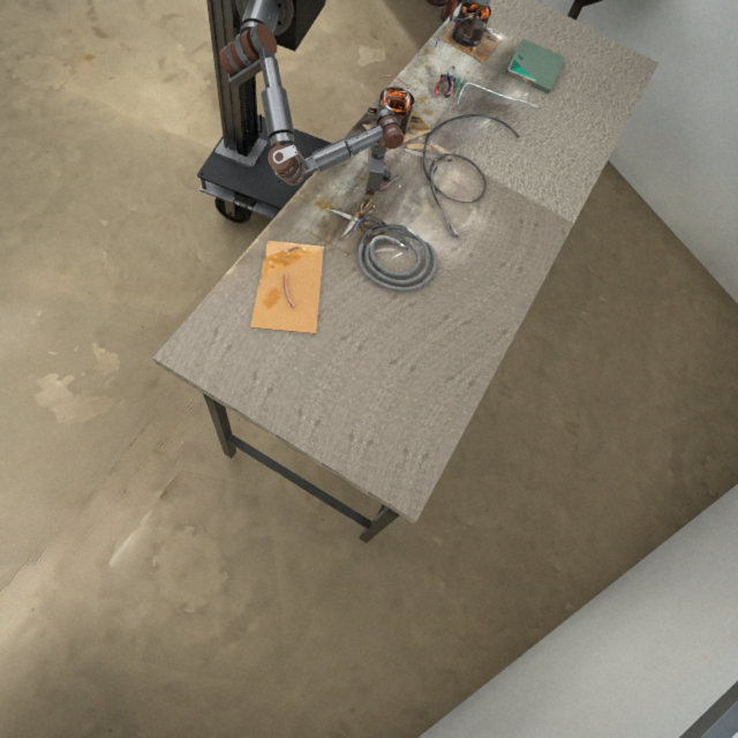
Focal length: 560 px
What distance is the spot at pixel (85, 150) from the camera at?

10 feet

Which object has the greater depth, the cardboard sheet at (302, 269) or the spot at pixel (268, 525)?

the spot at pixel (268, 525)

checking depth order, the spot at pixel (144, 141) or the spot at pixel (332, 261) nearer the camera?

the spot at pixel (332, 261)

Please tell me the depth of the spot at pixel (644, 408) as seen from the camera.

9 feet

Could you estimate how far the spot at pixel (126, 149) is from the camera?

10 feet

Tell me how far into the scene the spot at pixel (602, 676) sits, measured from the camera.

5 feet

